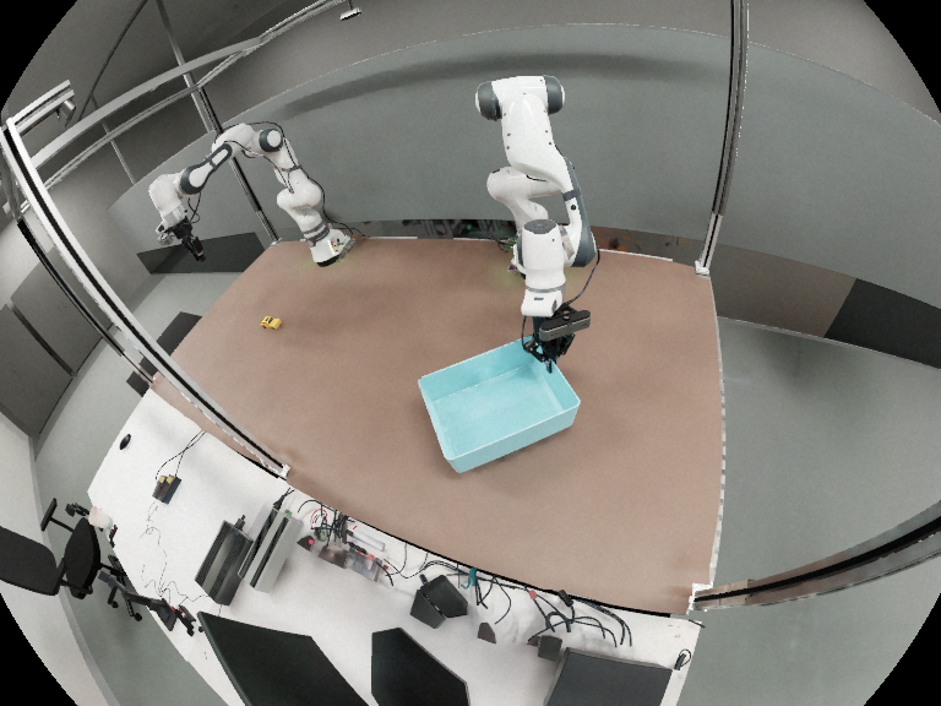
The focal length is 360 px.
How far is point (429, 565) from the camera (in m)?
0.733
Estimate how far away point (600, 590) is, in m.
0.621
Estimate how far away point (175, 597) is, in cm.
69.8
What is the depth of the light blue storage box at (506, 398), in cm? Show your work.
Real size ≈ 33.0 cm
Opposite edges: (433, 427), (563, 377)
Size in the image = √((563 - 433)² + (427 - 377)²) = 139 px
Depth = focal length · real size / size in the image = 360 · 33.0 / 139 = 85.5 cm
